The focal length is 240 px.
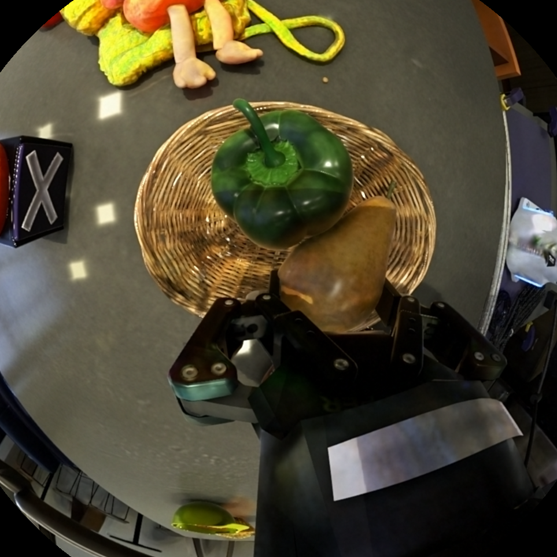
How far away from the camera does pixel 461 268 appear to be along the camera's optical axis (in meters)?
0.243

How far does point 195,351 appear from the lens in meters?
0.080

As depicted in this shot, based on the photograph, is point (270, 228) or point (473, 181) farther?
point (473, 181)

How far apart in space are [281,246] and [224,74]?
6.62 inches

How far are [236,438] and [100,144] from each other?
0.420 metres

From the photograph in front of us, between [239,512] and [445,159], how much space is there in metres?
1.000

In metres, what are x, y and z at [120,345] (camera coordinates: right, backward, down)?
(-0.188, -0.232, 0.080)

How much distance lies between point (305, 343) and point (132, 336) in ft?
0.766

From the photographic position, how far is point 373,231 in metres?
0.130

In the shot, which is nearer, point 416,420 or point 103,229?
point 416,420

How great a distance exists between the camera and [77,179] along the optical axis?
16.2 centimetres

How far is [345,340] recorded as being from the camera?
0.303ft

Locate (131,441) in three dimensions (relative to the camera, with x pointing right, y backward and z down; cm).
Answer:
(-27.2, -30.8, 30.2)

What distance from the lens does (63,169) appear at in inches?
5.73

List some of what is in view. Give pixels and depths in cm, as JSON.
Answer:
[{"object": "small wicker basket", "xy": [148, 236], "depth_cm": 14.3}, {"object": "dark green bell pepper", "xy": [251, 184], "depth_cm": 11.4}]

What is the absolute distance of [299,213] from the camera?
0.352ft

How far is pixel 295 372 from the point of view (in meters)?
0.076

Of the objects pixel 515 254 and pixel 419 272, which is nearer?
pixel 419 272
